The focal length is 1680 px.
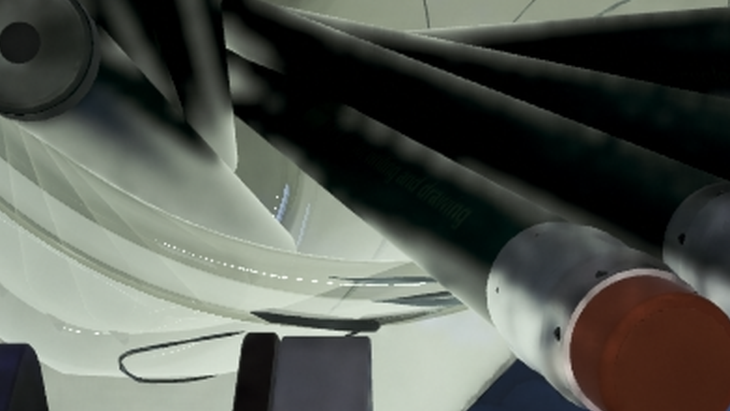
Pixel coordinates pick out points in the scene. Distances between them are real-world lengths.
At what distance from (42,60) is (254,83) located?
0.10m

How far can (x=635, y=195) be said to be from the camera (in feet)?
0.34

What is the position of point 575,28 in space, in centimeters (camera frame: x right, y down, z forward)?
(1.8, -1.5, 14.3)

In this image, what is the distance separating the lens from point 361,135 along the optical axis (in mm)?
132

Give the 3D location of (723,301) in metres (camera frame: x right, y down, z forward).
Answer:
(0.020, 0.005, 0.092)

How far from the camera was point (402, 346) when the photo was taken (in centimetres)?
26.3

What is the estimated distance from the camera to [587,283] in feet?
0.26

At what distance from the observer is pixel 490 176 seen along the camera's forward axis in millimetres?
125

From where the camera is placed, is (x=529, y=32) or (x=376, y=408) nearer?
(x=529, y=32)

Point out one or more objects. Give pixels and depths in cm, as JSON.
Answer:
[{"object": "pencil", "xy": [549, 284], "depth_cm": 8.0}]

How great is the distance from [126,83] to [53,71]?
0.43 inches

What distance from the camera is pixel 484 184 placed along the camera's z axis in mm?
104

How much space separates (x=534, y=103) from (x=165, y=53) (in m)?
0.04

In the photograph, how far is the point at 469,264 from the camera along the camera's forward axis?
0.09m

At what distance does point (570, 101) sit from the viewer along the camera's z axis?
12.7cm

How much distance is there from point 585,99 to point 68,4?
0.05 m
